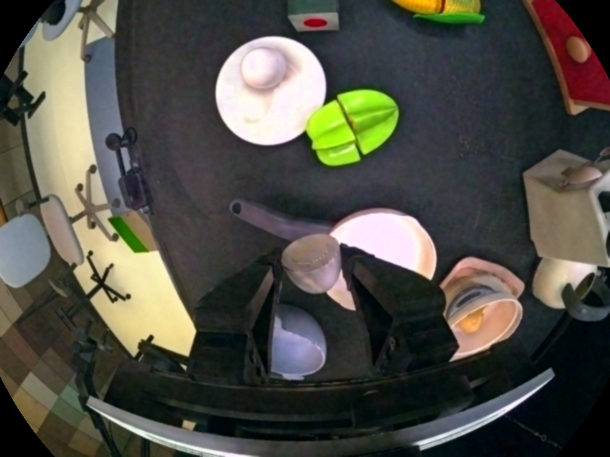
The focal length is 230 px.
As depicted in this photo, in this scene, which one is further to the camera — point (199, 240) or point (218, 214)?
point (199, 240)

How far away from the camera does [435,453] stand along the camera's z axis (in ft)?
1.068

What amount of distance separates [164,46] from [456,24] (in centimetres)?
29.1

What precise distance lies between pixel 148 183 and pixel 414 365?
1.040ft

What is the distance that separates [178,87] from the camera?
7.38 inches

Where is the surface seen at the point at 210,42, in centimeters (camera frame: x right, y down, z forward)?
(-9.2, -18.0, 16.2)

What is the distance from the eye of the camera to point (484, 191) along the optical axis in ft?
0.615

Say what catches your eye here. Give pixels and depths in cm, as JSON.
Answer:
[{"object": "green toy food", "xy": [322, 125], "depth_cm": 15.5}]

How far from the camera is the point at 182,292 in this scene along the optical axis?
0.333 m

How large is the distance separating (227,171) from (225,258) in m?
0.112

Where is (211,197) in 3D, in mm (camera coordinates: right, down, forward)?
(-103, -34, 242)

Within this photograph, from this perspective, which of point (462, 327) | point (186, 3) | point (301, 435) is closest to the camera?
point (301, 435)

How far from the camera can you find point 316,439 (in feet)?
0.221

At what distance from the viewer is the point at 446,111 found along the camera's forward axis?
0.534 ft

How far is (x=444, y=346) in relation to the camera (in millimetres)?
59

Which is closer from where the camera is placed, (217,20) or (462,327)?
(217,20)

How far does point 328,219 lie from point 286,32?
7.25 inches

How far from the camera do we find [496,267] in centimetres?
21.1
